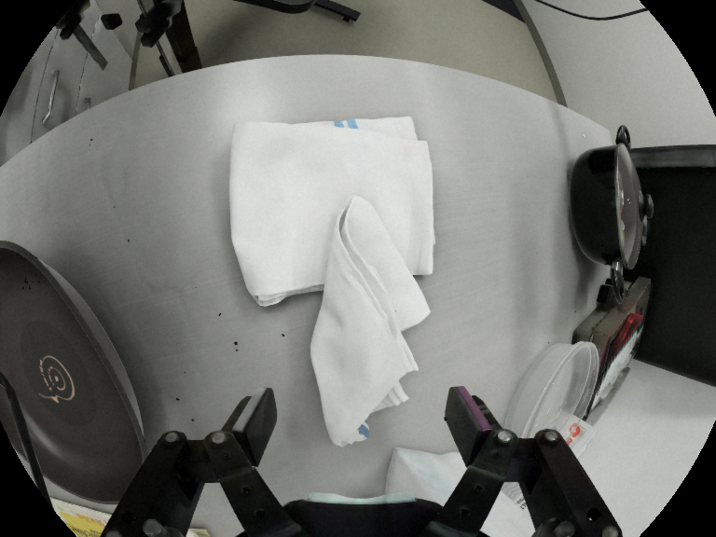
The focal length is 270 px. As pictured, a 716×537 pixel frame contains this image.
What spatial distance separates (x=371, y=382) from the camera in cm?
20.1

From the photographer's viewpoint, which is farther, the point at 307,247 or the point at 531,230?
the point at 531,230

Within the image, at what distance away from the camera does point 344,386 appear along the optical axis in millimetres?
210

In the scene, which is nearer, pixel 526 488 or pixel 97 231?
pixel 526 488

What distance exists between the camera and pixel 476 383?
33.9 centimetres

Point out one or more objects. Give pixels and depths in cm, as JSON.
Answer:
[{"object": "black pot", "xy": [594, 216], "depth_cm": 32.6}]

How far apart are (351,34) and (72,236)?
1578 millimetres

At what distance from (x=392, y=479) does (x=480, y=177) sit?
425mm

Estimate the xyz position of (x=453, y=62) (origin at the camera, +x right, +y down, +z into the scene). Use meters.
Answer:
(0.624, -1.343, 1.311)

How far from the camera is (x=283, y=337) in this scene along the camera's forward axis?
240 mm

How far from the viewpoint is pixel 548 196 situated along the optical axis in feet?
1.171

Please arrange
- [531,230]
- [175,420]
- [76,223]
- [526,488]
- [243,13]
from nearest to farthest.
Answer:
[526,488], [76,223], [175,420], [531,230], [243,13]

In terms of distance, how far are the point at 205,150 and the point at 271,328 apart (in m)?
0.175

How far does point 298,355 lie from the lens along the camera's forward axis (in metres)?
0.247

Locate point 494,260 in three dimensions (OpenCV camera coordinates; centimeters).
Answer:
(17.9, -1.0, 32.0)

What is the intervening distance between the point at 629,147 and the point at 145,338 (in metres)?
0.871

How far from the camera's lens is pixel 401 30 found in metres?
1.168

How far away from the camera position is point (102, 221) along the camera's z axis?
0.166 m
